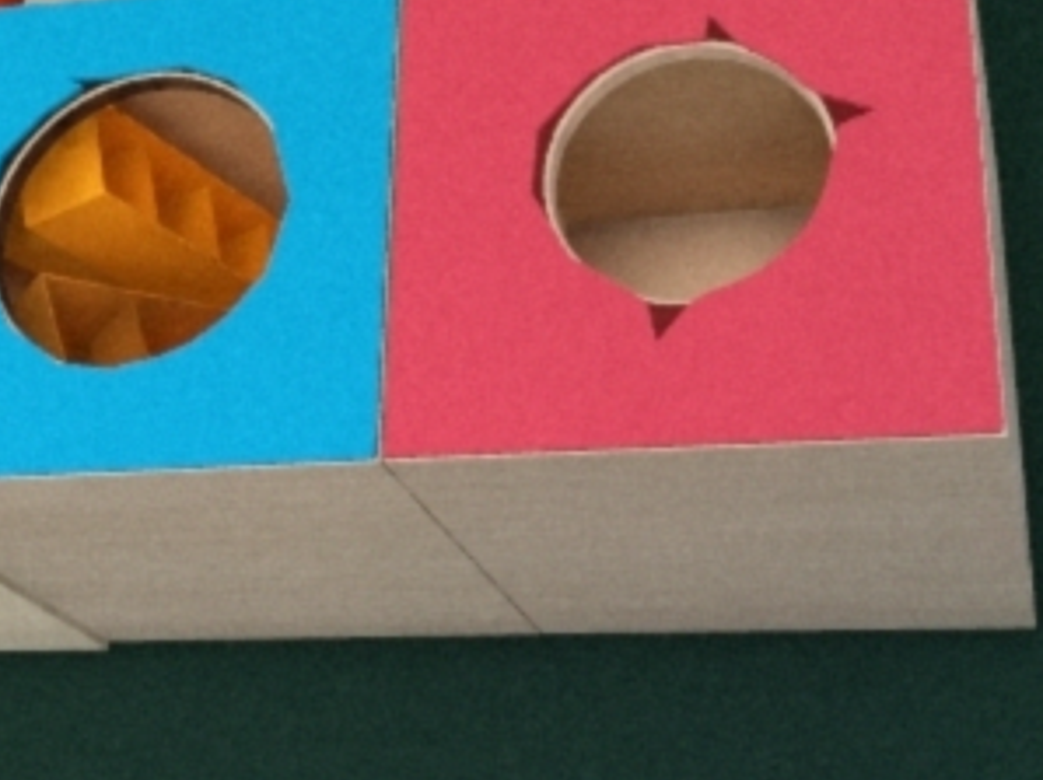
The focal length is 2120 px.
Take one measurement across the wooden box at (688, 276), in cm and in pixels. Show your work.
Actual span ≈ 12.8 cm
Endpoints: (392, 302), (1003, 249)
Apparent span = √((1003 − 392)² + (302 − 249)²) = 613 px
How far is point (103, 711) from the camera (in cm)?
61.7
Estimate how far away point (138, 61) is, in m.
0.525
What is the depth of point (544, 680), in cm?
57.6
